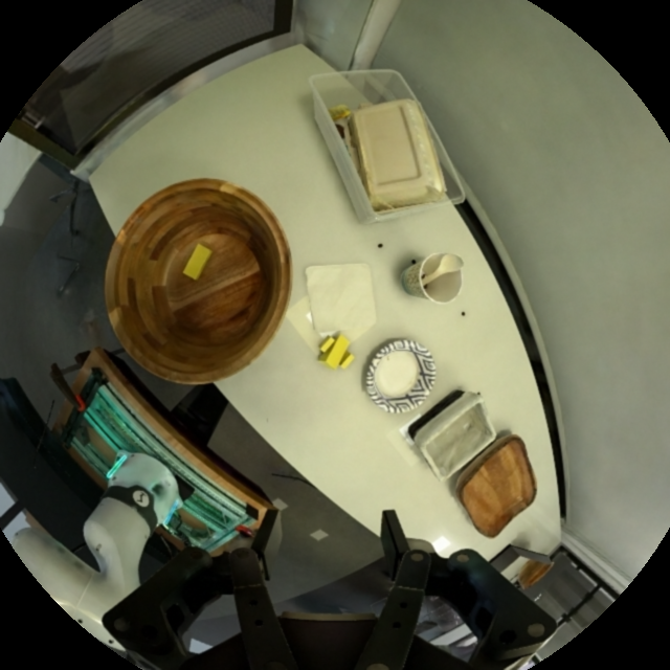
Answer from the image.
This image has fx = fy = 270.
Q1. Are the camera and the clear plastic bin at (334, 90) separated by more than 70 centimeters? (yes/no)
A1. No

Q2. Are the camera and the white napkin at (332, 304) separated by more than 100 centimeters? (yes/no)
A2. No

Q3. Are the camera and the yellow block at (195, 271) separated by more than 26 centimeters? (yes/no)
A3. Yes

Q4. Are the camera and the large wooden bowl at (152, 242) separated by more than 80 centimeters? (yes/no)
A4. No

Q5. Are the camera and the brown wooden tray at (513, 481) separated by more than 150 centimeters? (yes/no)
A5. No

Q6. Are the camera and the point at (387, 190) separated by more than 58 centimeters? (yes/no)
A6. No

